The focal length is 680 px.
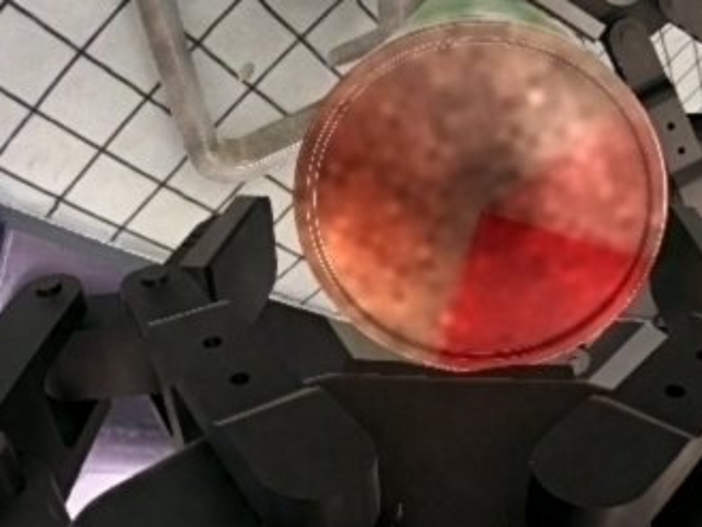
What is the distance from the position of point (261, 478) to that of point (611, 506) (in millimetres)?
31

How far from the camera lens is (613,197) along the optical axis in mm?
114

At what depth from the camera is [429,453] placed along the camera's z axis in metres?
0.075

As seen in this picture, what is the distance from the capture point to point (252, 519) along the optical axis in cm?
6.7

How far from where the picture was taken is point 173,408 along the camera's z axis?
0.306 ft

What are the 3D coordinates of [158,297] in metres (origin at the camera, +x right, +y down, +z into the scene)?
(-0.031, 0.006, 0.106)

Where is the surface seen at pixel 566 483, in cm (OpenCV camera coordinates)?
(1.9, 2.0, 5.7)

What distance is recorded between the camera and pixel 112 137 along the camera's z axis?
0.337 meters

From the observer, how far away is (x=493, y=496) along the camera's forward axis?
0.068 metres

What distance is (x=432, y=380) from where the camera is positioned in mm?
87

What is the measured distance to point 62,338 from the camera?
0.102m

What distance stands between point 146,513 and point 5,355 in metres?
0.039

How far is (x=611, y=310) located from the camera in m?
0.122

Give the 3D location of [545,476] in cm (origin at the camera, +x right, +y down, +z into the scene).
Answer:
(1.7, 2.0, 5.8)
